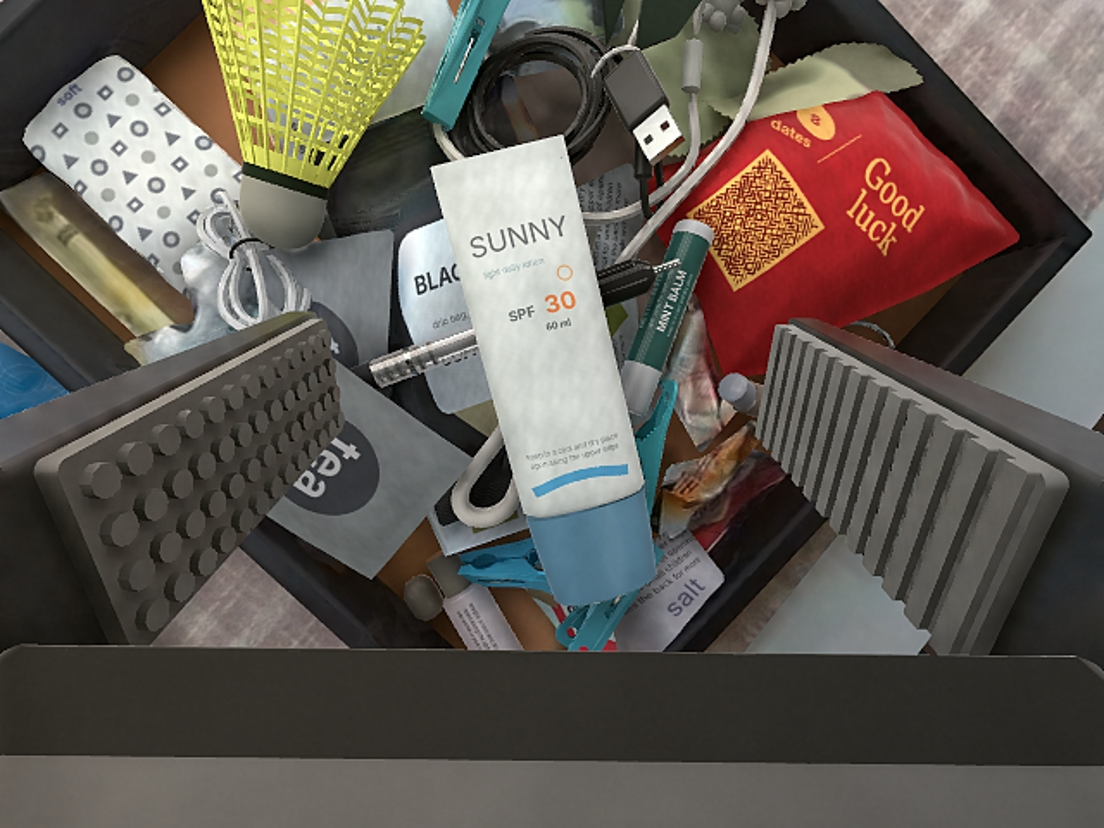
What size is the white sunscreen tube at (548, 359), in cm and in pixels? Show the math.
Real size ~ 11.6 cm
Opposite edges: (496, 150), (585, 508)
Apparent size = sqrt((585 - 496)**2 + (508 - 150)**2) = 369 px
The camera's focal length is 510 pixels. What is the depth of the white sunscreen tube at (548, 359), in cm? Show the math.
Depth = focal length * real size / apparent size = 510 * 11.6 / 369 = 16.0 cm
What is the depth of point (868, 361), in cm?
6.9
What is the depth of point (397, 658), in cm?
2.3
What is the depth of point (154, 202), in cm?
20.4
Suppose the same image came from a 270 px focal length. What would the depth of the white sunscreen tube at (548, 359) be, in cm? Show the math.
Depth = focal length * real size / apparent size = 270 * 11.6 / 369 = 8.5 cm
